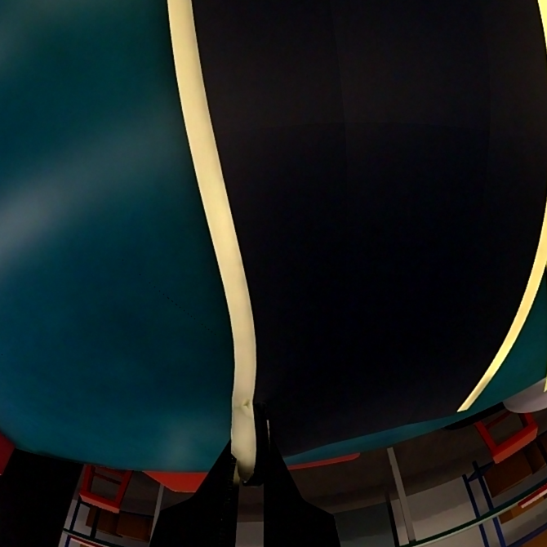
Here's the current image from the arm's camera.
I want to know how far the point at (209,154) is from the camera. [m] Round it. 0.04
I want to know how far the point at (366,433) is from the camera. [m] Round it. 0.10
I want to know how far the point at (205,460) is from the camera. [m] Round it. 0.12
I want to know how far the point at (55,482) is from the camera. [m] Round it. 0.22
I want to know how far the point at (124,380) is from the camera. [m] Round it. 0.09
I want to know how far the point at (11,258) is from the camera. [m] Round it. 0.06
